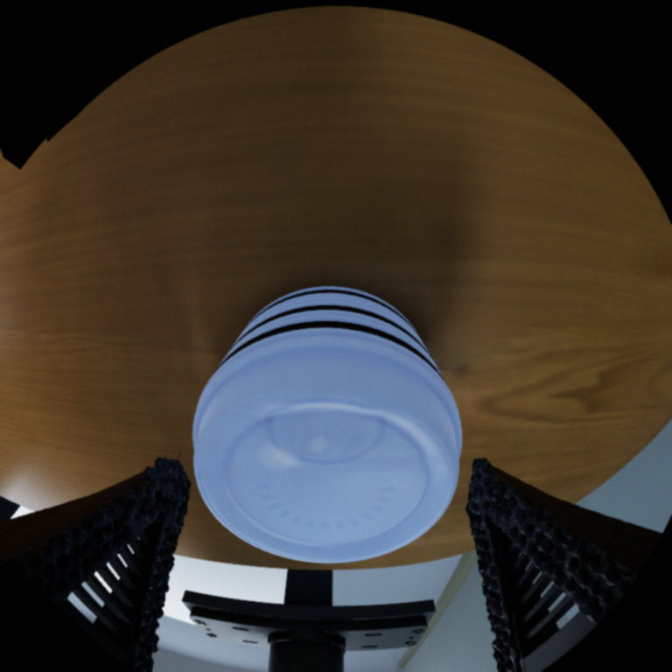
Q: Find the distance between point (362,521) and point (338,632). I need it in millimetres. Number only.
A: 207
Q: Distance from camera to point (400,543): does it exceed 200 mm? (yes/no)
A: no
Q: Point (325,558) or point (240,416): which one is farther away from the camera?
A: point (325,558)
